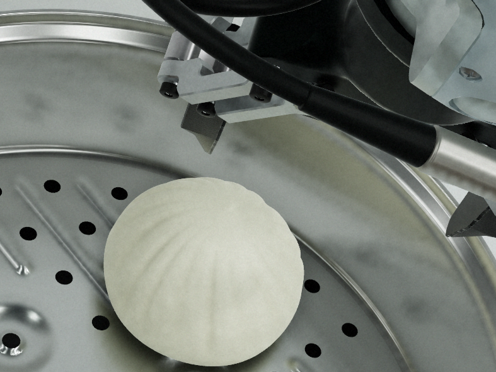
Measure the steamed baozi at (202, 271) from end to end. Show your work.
Physical span ≈ 7.7 cm
Edges: (104, 271), (303, 271)
Span in pixels = 303 - 104 = 199 px
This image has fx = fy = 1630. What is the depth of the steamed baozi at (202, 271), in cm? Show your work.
Distance from the camera = focal length · physical span / span in pixels = 1630 · 7.7 / 199 = 63.1 cm
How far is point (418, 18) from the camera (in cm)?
35.3
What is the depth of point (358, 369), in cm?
65.4
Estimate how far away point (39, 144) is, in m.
0.68
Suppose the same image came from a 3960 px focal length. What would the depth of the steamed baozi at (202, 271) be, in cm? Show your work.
Distance from the camera = focal length · physical span / span in pixels = 3960 · 7.7 / 199 = 153.2 cm
